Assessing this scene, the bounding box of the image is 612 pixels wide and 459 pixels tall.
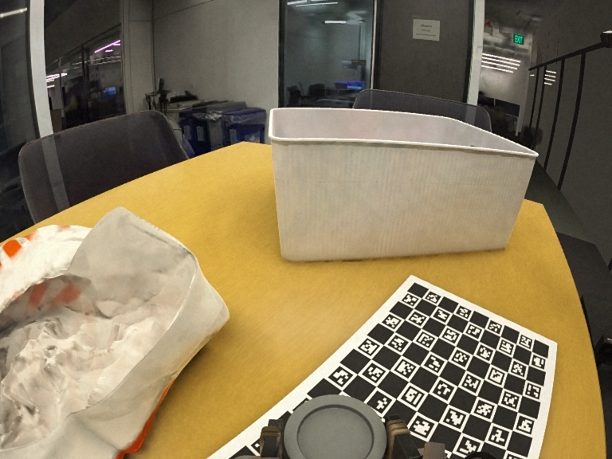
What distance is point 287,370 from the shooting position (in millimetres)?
250

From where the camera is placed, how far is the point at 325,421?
13.0cm

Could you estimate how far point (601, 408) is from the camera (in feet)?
0.55

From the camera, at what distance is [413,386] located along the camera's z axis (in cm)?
22.2

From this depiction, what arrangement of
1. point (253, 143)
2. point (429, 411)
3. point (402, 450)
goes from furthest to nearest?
point (253, 143)
point (429, 411)
point (402, 450)

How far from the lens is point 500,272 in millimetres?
373

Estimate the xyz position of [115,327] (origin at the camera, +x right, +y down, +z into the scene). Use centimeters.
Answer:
(-18.0, 9.3, 24.6)

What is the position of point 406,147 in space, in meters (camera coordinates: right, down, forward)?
(0.113, -0.091, 0.327)

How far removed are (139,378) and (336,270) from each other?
10.38 inches

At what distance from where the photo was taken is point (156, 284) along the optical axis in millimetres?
262

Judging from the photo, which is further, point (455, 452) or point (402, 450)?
point (455, 452)

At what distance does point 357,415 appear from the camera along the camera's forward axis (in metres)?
0.13

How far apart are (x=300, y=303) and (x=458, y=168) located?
9.76 inches

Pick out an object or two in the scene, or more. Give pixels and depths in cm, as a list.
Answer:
- white plastic basket (355,174): 33.9 cm

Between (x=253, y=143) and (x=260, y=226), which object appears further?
(x=253, y=143)

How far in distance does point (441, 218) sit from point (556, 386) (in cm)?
25.1

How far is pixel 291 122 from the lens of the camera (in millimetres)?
572

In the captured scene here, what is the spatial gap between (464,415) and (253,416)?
0.543 ft
